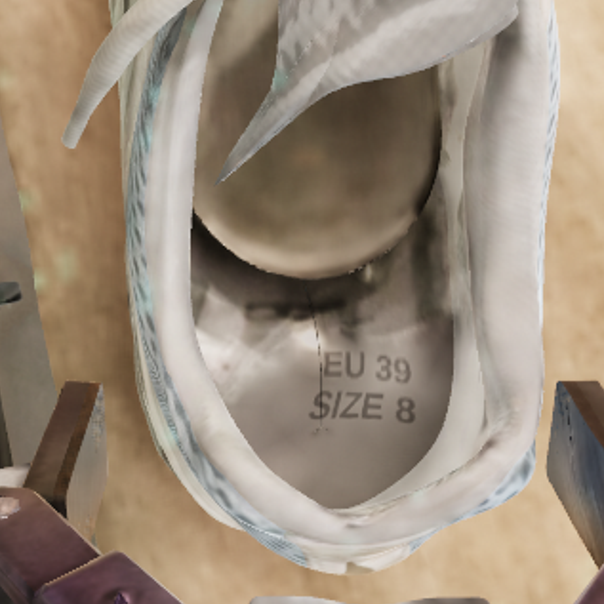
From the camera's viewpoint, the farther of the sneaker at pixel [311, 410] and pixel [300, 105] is the sneaker at pixel [311, 410].
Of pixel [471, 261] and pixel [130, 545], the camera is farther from pixel [130, 545].
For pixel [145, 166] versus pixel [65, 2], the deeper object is pixel [65, 2].
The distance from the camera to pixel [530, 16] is 14.1 cm.
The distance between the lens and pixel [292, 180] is 20.8 cm.
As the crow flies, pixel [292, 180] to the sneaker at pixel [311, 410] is 5.5 cm.
